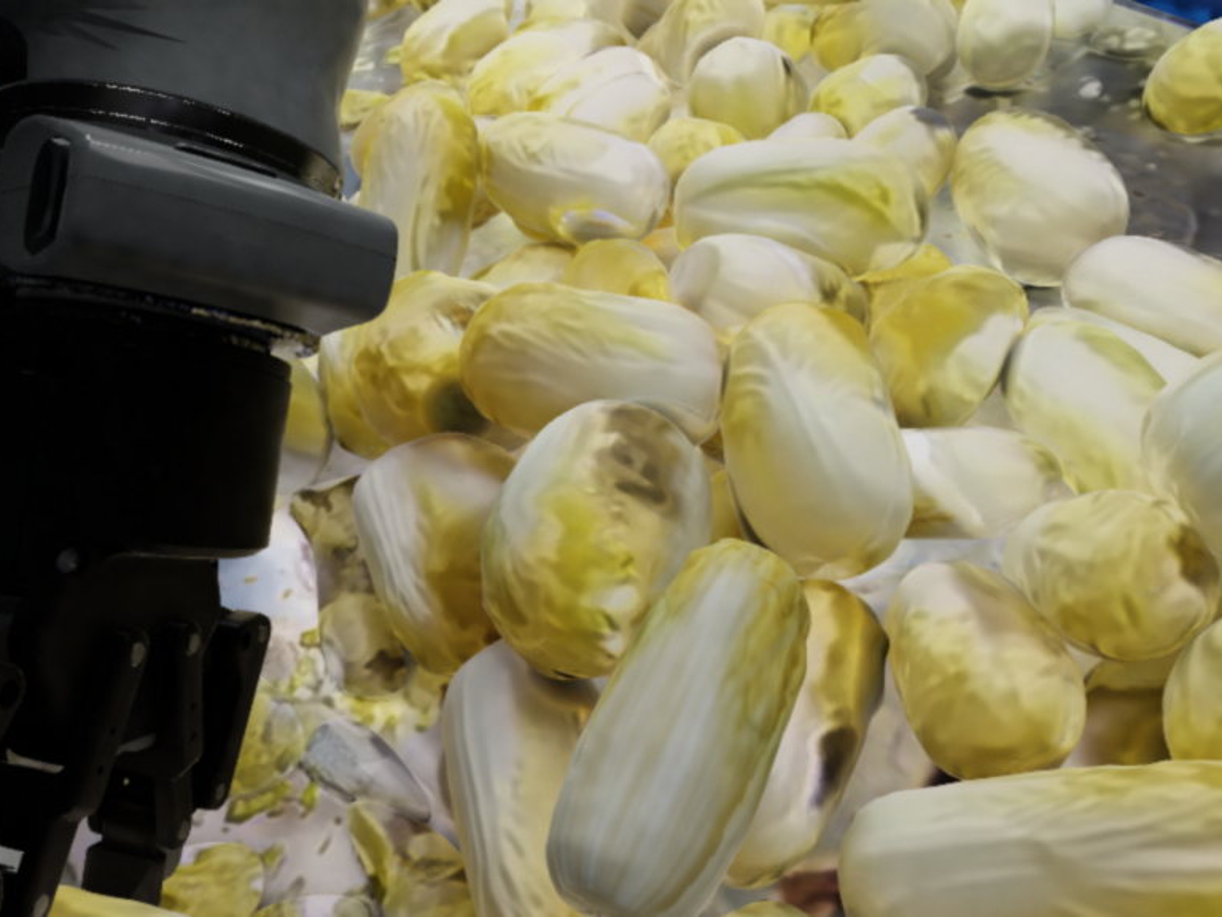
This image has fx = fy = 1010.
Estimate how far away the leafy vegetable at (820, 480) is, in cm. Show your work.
Real span: about 13.4 cm
Edges: (770, 307), (849, 577)
Span in pixels = sqrt((849 - 770)^2 + (577 - 307)^2) = 281 px
Distance = focal length * real span / span in pixels = 1010 * 13.4 / 281 = 48.2 cm
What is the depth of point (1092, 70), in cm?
91.8
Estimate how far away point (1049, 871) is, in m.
0.303
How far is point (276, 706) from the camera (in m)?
0.469
